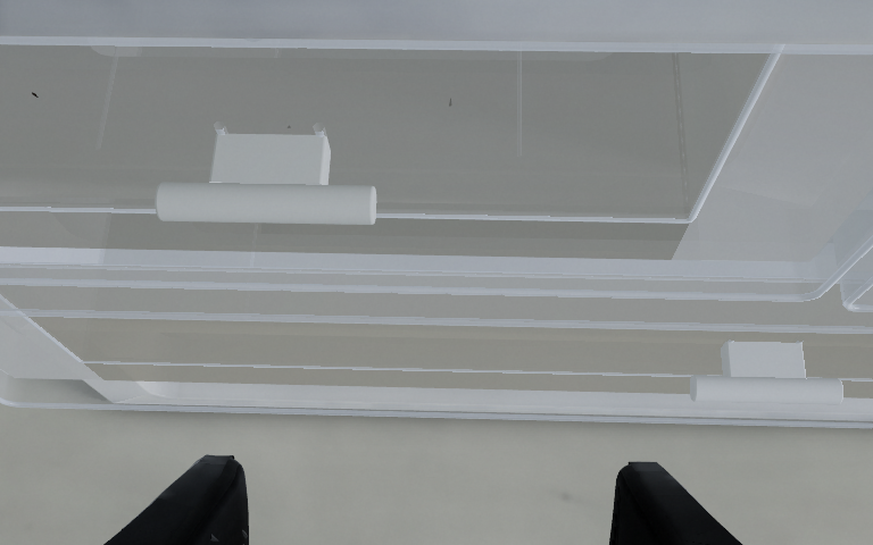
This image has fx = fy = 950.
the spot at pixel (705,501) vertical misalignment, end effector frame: 9.4 centimetres down.
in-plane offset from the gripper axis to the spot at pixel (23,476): 13.1 centimetres to the left and 9.2 centimetres down.
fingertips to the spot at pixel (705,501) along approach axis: 14.2 centimetres.
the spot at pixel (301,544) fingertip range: 17.5 centimetres.
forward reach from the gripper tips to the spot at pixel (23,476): 14.9 centimetres.
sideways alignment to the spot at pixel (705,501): 8.0 centimetres to the right.
